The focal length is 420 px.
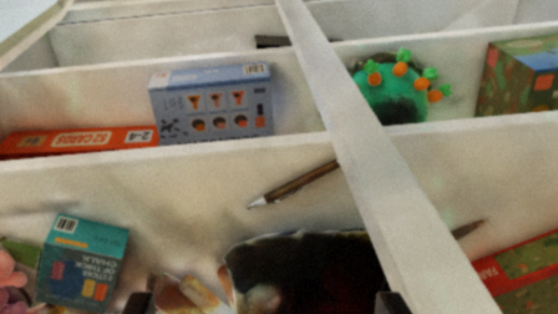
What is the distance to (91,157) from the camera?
17.36 inches

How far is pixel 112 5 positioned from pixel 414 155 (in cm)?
76.0

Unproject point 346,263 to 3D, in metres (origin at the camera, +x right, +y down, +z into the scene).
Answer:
(0.070, 0.113, 0.455)

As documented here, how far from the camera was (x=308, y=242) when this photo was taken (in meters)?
0.473

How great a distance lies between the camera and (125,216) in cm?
47.7

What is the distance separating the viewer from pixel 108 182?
0.449 metres

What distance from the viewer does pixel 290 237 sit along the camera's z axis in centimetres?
47.8

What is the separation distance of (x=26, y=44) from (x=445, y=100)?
747mm

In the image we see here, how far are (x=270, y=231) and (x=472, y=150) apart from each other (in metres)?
0.244

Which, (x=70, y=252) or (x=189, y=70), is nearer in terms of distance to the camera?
(x=70, y=252)

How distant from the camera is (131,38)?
93.6 centimetres

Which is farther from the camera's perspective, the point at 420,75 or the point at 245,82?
the point at 420,75

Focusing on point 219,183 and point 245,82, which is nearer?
point 219,183

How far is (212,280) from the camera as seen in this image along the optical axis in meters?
0.553

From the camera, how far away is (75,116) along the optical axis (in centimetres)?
70.9

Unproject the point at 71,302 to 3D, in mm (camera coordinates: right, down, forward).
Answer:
(-246, 171, 481)

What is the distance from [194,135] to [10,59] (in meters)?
0.330
